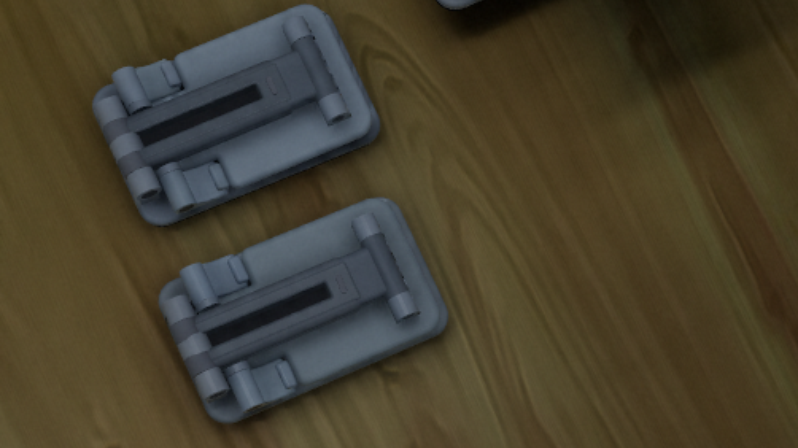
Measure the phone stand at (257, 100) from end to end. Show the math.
True size ≈ 10.9 cm
Opposite edges: (114, 159), (352, 62)
Size in the image = √((352 − 114)² + (159 − 62)²) = 257 px
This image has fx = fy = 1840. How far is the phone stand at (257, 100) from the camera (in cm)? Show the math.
Distance = focal length × true size ÷ size in the image = 1840 × 10.9 ÷ 257 = 78.0 cm
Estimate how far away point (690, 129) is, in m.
0.841
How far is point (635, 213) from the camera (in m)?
0.829
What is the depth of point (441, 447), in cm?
79.4
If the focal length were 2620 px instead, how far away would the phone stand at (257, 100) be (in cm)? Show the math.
Distance = focal length × true size ÷ size in the image = 2620 × 10.9 ÷ 257 = 111.1 cm
